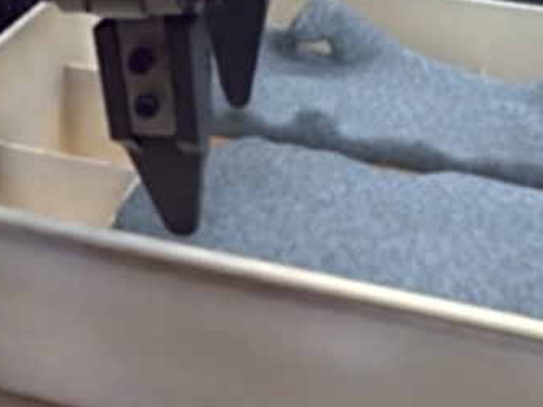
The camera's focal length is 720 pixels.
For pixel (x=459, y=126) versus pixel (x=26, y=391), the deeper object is pixel (x=459, y=126).
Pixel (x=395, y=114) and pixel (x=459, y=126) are 2.2 centimeters apart.
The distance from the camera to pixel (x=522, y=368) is 16.3 centimeters.
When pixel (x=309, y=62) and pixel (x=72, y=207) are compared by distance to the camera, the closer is pixel (x=72, y=207).
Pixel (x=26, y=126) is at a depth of 26.0 centimeters.
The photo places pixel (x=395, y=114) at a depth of 26.2 centimeters.
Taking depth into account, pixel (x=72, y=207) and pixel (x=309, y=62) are 11.1 centimeters apart.
